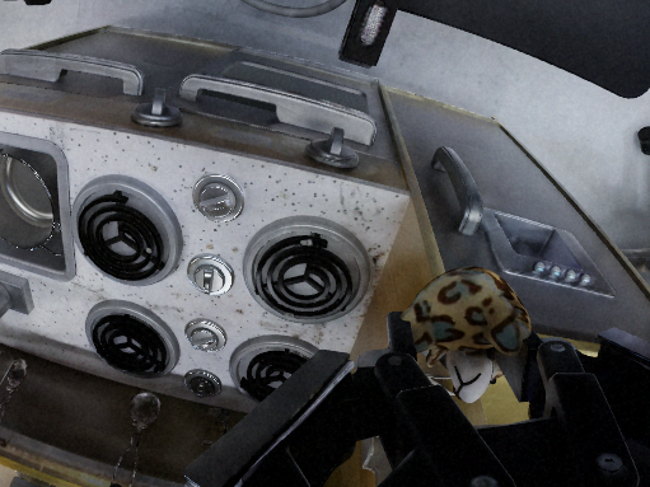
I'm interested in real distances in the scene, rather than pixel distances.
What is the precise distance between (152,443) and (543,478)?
0.579 metres

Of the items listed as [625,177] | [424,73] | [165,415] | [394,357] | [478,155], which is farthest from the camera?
[625,177]

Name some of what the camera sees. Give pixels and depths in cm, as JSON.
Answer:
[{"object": "stove knob", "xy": [216, 201], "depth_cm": 40.9}, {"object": "leopard print toy", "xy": [445, 307], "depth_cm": 15.0}]

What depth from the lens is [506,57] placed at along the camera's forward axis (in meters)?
0.848

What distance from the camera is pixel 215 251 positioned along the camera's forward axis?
46.1 centimetres

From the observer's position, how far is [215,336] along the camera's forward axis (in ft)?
1.691

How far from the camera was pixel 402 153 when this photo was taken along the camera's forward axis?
1.679 ft

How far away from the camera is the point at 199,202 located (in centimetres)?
42.5

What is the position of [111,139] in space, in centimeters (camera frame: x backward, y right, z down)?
(-39.7, -21.0, -10.2)

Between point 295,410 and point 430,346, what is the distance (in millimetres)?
76

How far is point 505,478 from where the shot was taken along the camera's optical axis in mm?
66

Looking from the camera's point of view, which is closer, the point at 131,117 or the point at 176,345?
the point at 131,117

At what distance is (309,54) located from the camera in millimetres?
876

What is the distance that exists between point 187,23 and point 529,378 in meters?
0.952

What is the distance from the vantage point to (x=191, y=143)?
15.92 inches

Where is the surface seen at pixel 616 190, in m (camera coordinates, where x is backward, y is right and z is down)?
(-0.991, 0.759, -0.144)

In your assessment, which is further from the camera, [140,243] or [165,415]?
[165,415]

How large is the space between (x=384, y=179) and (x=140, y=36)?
2.281 ft
